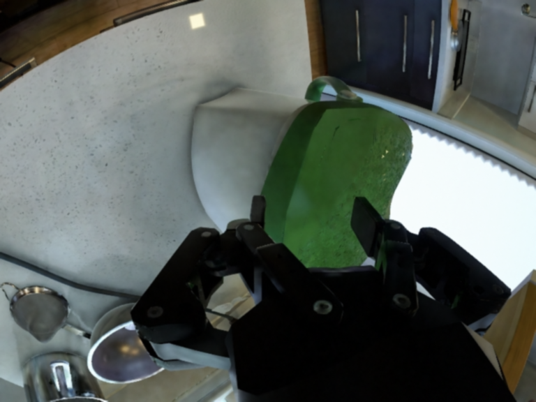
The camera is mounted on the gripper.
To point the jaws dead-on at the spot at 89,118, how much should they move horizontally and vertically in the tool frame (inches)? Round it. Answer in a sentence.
To center the spot at 89,118 on the tool axis, the gripper moves 9 in left and 2 in up.
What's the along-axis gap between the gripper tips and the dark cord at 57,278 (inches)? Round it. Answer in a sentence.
In the gripper's forward direction, the gap from the tips to the dark cord at 57,278 measures 2 in.
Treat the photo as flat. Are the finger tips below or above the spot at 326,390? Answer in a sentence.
In the photo, the finger tips are above the spot at 326,390.
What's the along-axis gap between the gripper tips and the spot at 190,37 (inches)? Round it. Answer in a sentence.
In the gripper's forward direction, the gap from the tips to the spot at 190,37 measures 7 in.
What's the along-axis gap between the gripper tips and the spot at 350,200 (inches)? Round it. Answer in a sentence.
In the gripper's forward direction, the gap from the tips to the spot at 350,200 measures 2 in.
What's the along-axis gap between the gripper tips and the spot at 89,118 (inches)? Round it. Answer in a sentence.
In the gripper's forward direction, the gap from the tips to the spot at 89,118 measures 4 in.
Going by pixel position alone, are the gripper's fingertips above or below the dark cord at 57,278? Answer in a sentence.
The gripper's fingertips appear above the dark cord at 57,278 in the picture.
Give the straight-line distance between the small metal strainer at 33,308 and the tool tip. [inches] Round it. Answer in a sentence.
The small metal strainer at 33,308 sits 15 in from the gripper's fingertips.
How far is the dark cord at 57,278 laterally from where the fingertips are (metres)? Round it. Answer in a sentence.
The arm's lateral step to align the jaws with the dark cord at 57,278 is 0.31 m left.
